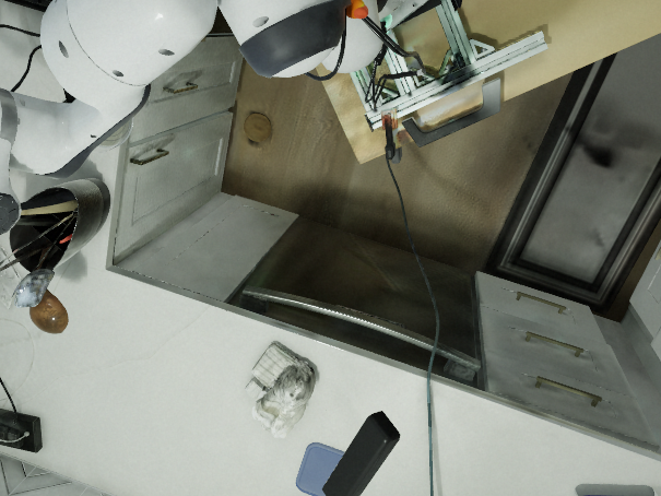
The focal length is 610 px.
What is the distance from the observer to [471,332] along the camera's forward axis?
1617mm

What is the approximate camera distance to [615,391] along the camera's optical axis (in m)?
1.487

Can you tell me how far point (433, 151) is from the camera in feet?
6.696

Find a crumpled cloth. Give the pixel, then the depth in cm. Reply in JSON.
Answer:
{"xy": [287, 398], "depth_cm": 124.8}

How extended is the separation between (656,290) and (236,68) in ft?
4.620

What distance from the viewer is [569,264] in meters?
2.078

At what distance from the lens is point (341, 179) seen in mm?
2129

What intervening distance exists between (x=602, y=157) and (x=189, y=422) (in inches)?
57.71

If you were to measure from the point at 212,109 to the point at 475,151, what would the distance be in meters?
0.852

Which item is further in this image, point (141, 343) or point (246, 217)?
point (246, 217)

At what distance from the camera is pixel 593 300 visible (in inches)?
82.84

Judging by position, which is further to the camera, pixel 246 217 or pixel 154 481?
pixel 246 217

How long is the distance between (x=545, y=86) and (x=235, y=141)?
3.377 ft

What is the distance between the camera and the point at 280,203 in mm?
2198

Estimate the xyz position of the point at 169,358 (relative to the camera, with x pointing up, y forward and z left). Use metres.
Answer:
(-0.256, 1.396, 0.371)

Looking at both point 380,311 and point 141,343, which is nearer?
point 141,343

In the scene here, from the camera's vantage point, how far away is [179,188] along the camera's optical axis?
171.2 centimetres

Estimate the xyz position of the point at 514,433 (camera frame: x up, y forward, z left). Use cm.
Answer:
(-39.3, 129.8, -38.8)
